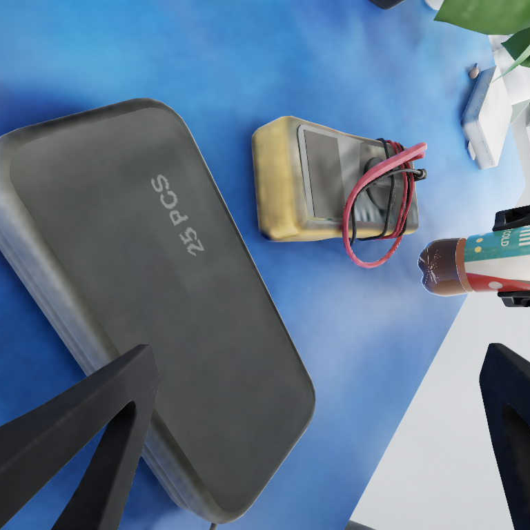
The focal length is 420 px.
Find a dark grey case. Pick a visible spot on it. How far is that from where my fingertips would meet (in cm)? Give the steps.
Where the fingertips would meet: pixel (316, 360), depth ≈ 11.3 cm
Dark grey case: pixel (105, 248), depth ≈ 17.8 cm
Ahead = object depth − fingertip depth = 17.8 − 11.3 = 6.5 cm
Right of the fingertips ≈ -8.9 cm
Down from the fingertips ≈ -3.3 cm
Straight-line distance = √(ahead² + right² + down²) = √(6.5² + (-8.9)² + (-3.3)²) = 11.5 cm
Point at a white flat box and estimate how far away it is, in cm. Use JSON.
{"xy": [491, 121], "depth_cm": 64.5}
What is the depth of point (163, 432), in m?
0.189
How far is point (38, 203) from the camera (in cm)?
16.1
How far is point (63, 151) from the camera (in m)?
0.169
